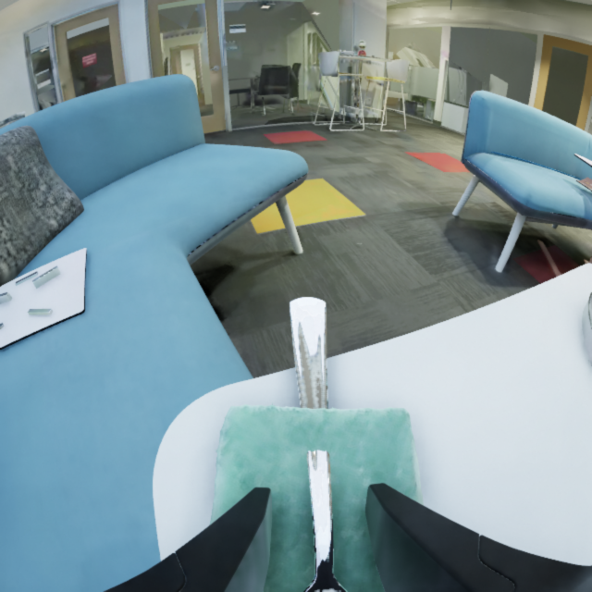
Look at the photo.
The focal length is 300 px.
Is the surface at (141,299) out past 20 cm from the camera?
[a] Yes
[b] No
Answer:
[a]
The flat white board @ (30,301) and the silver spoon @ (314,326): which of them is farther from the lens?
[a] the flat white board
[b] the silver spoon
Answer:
[a]
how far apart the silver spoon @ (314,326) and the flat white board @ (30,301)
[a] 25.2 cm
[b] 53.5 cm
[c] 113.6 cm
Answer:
[b]
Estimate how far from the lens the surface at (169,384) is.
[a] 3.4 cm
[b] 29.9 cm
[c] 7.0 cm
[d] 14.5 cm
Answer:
[b]
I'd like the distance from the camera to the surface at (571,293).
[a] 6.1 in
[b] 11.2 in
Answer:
[a]
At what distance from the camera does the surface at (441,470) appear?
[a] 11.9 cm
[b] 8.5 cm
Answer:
[b]
